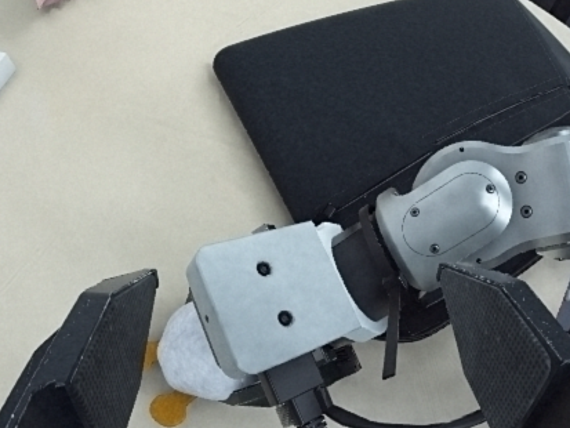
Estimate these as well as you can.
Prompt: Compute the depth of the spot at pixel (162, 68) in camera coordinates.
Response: 365 millimetres

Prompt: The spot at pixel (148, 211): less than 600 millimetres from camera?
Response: yes

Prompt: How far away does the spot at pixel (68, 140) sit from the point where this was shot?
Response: 330 millimetres

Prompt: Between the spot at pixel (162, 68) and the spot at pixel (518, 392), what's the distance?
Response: 383 millimetres

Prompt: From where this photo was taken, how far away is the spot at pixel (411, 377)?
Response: 268 millimetres

